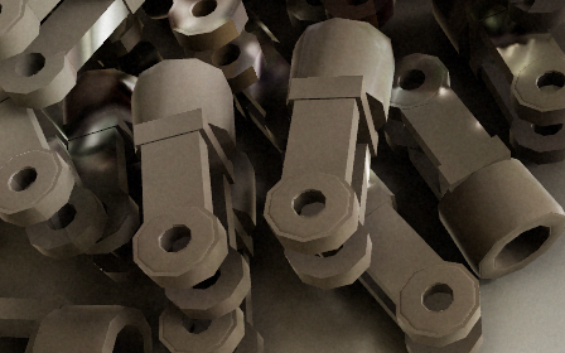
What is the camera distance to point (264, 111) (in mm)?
113

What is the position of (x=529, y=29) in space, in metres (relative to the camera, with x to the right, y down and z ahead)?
(0.035, -0.021, 0.107)

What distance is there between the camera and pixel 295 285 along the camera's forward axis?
0.360 ft

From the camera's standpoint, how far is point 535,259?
0.332ft

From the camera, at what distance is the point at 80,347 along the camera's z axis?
9.9 cm

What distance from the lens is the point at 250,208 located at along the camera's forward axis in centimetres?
11.0

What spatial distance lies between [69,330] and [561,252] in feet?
0.220

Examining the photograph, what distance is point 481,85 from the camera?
121 millimetres

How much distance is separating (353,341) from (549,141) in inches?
1.58

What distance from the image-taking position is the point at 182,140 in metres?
0.096

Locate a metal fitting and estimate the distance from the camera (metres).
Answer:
(530, 222), 0.092 metres

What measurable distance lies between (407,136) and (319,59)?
0.95 inches

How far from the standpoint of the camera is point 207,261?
0.280 ft

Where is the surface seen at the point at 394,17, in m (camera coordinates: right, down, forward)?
(0.019, -0.027, 0.133)
